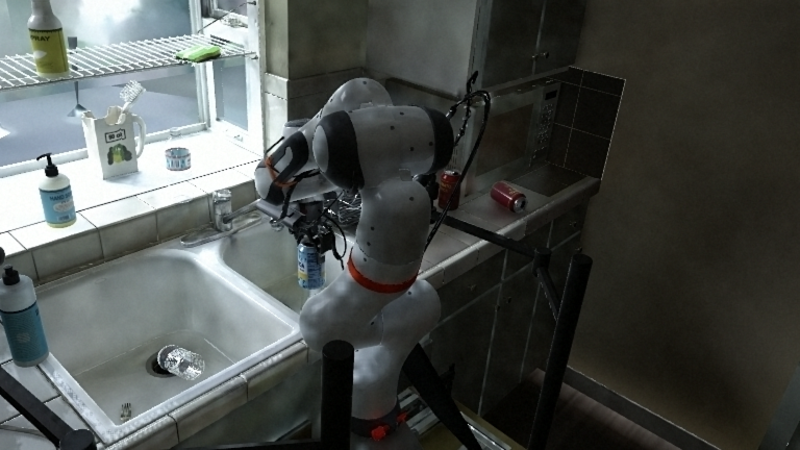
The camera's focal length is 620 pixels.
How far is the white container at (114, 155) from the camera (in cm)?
173.2
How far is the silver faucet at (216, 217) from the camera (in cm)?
166.5
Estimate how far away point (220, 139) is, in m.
2.080
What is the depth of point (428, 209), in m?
0.907
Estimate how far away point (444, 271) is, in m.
1.634
